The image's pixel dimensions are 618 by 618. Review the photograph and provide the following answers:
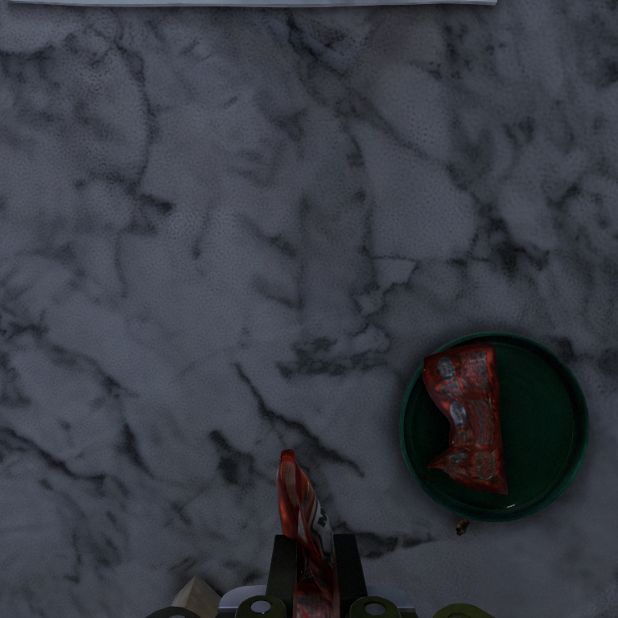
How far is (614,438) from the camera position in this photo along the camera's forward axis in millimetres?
244

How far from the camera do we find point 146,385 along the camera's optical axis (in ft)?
0.78

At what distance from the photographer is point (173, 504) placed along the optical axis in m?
0.24

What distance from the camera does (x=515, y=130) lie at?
24.2cm

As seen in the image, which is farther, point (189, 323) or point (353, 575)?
point (189, 323)

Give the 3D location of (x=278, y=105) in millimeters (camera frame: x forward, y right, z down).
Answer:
(239, -14, -95)

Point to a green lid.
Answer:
(533, 378)

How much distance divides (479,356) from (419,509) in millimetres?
77

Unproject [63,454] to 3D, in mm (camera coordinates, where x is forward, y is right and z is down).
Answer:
(238, -113, 67)

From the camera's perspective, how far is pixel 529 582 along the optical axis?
0.24 m

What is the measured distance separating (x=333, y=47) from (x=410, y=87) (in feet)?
0.13

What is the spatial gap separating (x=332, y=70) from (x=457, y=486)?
0.20 m

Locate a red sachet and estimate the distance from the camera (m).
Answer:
(467, 372), 0.232 m

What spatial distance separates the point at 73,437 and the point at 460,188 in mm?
214

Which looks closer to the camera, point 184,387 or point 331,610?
point 331,610

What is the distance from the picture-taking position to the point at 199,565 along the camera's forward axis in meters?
0.24

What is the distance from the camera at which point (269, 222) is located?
0.24 m

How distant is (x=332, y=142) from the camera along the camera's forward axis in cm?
24.0
